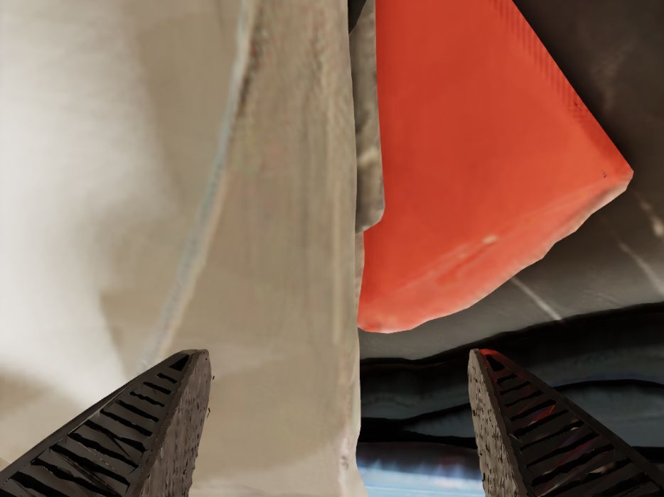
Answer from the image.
**In this image, how far are the gripper's fingertips from point (445,390)? Reply in plain English.**
Approximately 15.9 cm.

**Find the left/right offset of point (474,60) relative to the tips of the gripper. Reply in plain English.**
Roughly 3.5 cm to the right.

**What lateral correction lines the TCP up with point (466,463)? Reply in plain English.**
Close to 4.6 cm to the right.

**Would a 3 cm advance of the TCP along its approach vector fall short of point (466,463)?**
yep

**How far in front of the end effector tip, along its axis, is point (474,60)? Reply in plain English.**
Looks like 7.3 cm.

